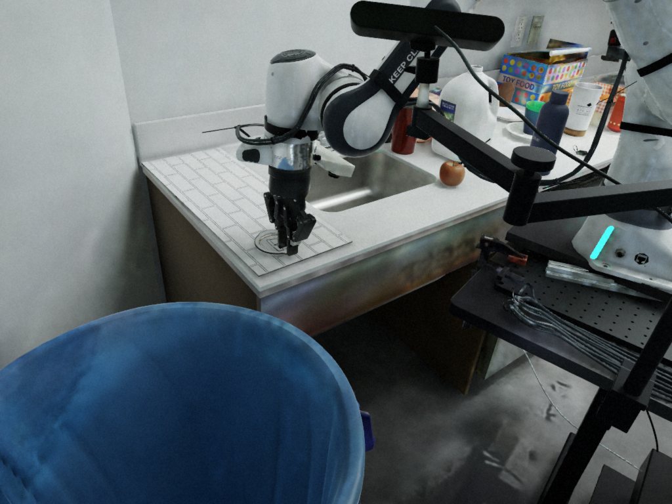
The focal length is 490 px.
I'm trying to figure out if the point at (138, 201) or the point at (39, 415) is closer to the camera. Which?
the point at (39, 415)
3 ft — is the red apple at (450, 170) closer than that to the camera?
no
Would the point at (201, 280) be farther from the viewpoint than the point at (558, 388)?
no
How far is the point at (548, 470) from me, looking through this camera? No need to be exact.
roughly 5 ft
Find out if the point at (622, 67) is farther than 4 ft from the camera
no
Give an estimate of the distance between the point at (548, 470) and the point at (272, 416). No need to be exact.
roughly 4 ft
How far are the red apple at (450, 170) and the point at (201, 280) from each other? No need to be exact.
roughly 2 ft
